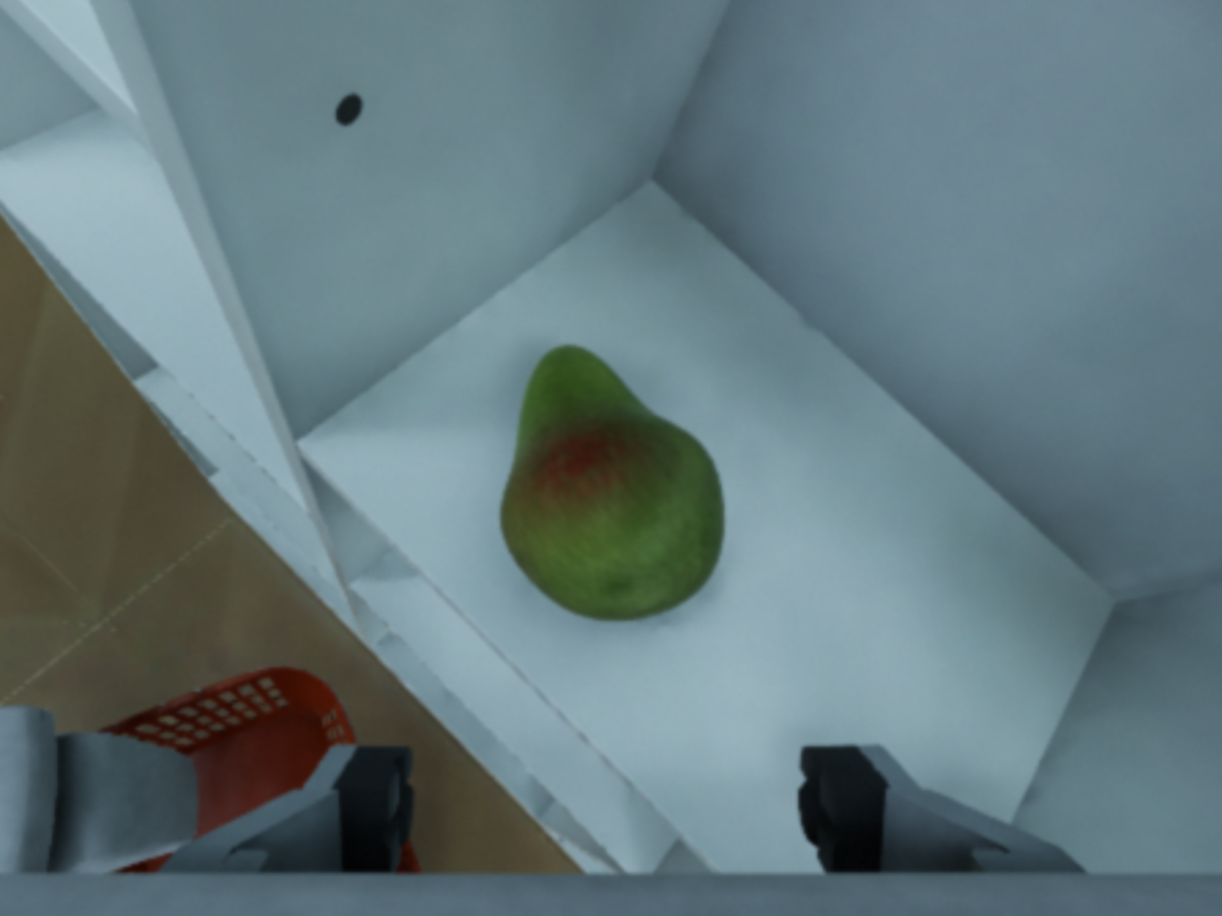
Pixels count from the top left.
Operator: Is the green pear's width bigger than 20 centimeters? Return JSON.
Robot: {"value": false}
